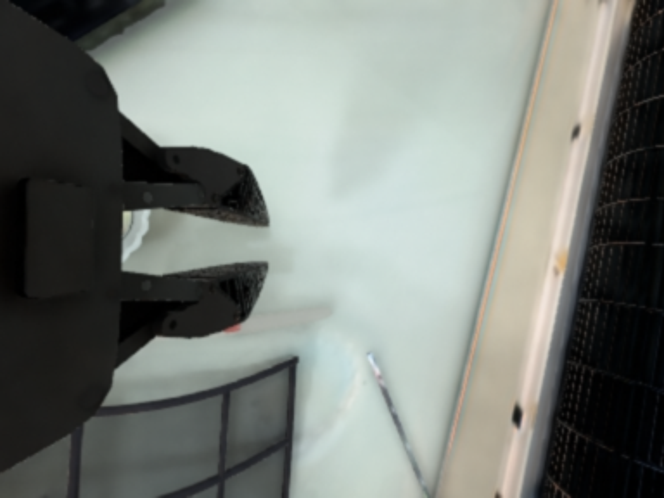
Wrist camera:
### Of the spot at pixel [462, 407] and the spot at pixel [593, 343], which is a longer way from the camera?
spot at pixel [462, 407]

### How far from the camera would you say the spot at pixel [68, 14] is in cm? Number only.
21.5

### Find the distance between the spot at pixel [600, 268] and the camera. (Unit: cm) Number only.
23.9

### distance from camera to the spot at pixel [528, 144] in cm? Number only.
28.7

